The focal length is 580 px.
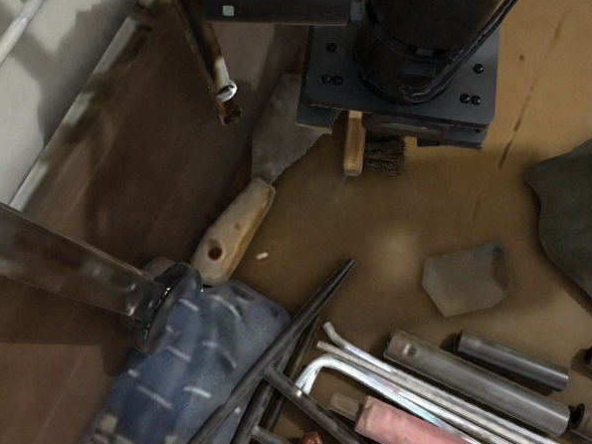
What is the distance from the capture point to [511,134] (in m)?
0.430

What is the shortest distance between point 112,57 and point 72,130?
0.141 ft

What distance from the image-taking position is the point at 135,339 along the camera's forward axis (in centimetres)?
33.3

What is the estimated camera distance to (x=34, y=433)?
13.02 inches

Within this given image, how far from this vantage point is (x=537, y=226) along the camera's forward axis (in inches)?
16.14

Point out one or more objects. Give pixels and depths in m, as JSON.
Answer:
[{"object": "putty scraper", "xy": [220, 243], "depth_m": 0.410}, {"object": "short metal tube", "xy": [588, 419], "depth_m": 0.357}]

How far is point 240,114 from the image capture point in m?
0.353

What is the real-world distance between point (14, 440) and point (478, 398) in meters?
0.278

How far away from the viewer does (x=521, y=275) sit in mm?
402

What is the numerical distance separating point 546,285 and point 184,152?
261mm

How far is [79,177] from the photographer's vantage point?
0.933ft

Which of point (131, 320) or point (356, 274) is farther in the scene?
point (356, 274)

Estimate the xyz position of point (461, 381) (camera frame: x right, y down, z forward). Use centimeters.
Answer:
(10.6, 10.2, 36.9)

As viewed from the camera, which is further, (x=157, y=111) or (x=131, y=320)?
(x=131, y=320)

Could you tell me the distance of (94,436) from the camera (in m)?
0.378

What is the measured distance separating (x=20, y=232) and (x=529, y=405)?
313 millimetres

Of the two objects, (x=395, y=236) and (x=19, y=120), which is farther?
(x=395, y=236)

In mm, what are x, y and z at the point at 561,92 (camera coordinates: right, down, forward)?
(200, -98, 436)
